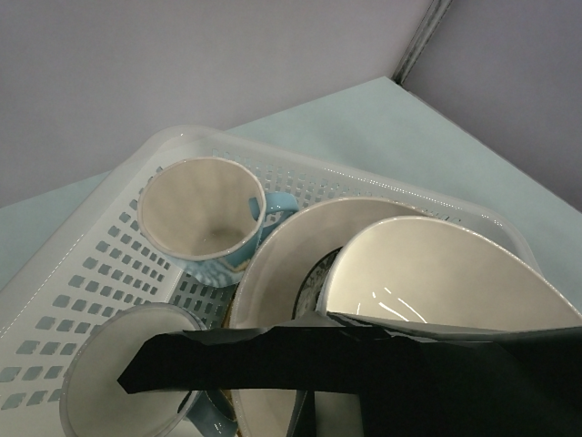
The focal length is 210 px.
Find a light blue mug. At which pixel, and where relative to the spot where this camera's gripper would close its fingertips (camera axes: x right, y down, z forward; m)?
(215, 198), offset (-0.083, -0.053, 0.124)

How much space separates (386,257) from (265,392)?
0.382ft

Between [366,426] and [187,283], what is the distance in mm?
240

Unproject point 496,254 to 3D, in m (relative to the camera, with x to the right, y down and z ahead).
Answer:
(0.104, 0.018, 0.107)

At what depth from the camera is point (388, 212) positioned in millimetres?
176

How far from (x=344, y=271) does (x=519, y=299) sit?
0.285 feet

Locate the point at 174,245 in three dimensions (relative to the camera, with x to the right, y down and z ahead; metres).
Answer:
(-0.099, 0.023, 0.180)

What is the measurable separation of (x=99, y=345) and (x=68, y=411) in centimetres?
2.9

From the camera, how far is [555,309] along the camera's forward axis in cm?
9.6

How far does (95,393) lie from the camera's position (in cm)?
12.5

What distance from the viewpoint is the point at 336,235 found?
199 mm

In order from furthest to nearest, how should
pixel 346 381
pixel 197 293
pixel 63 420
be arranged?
pixel 197 293
pixel 63 420
pixel 346 381

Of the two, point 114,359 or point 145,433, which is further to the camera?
point 114,359

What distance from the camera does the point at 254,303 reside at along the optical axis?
0.15m

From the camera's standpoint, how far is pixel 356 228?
7.72 inches

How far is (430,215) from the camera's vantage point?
162 millimetres

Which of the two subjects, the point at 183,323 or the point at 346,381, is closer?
the point at 346,381

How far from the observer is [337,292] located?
0.12 metres
